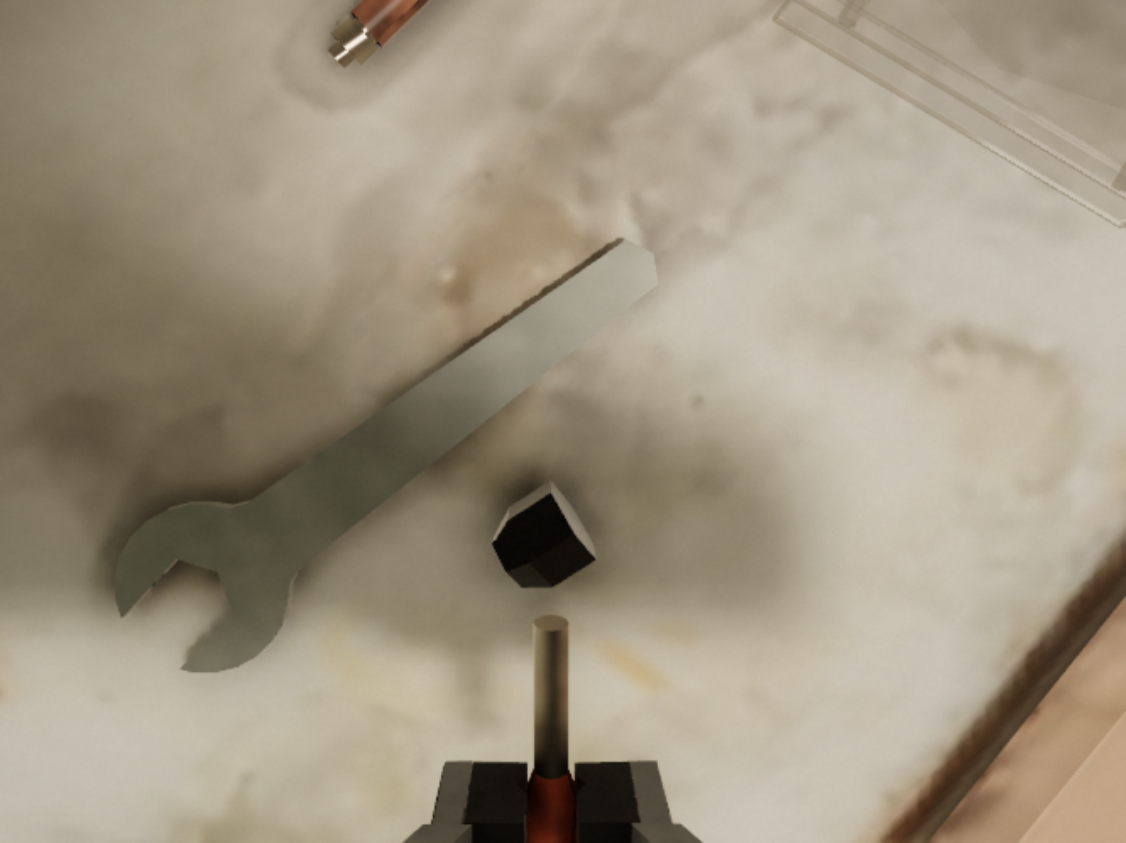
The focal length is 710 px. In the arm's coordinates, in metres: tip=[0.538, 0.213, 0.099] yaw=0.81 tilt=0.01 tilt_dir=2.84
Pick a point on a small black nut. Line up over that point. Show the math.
Small black nut: pixel (540, 526)
Spot straight below the gripper: (549, 675)
Error right in the picture ≈ -0.002 m
Error up in the picture ≈ 0.041 m
Picture right, in the arm's axes = (cos(yaw), sin(yaw)) = (cos(0.81), sin(0.81)) = (0.689, 0.724)
Picture up, in the arm's axes = (-sin(yaw), cos(yaw)) = (-0.724, 0.689)
Move = error right × picture right + error up × picture up = -0.002 × (0.689, 0.724) + 0.041 × (-0.724, 0.689) = (-0.031, 0.027) m
New position = tip + move = (0.538, 0.213) + (-0.031, 0.027) = (0.507, 0.240) m
Length of the move = √((-0.031)² + 0.027²) = 0.041 m
Lined up before the move (within 0.02 m)? 0.041 ≥ 0.02, so no
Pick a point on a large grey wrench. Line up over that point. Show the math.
Large grey wrench: pixel (332, 505)
Spot straight below the gripper: (549, 675)
Error right in the picture ≈ -0.049 m
Error up in the picture ≈ 0.042 m
Picture right, in the arm's axes = (cos(yaw), sin(yaw)) = (cos(0.81), sin(0.81)) = (0.689, 0.724)
Picture up, in the arm's axes = (-sin(yaw), cos(yaw)) = (-0.724, 0.689)
Move = error right × picture right + error up × picture up = -0.049 × (0.689, 0.724) + 0.042 × (-0.724, 0.689) = (-0.064, -0.007) m
New position = tip + move = (0.538, 0.213) + (-0.064, -0.007) = (0.474, 0.206) m
Length of the move = √((-0.064)² + (-0.007)²) = 0.064 m
Lined up before the move (within 0.02 m)? 0.064 ≥ 0.02, so no
